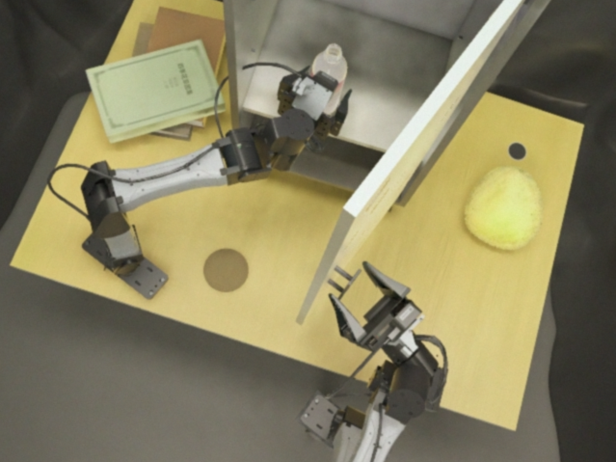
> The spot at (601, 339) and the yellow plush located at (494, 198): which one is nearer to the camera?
yellow plush located at (494, 198)
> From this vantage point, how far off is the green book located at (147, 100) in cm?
154
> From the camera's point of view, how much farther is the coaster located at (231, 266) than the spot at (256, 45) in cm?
29
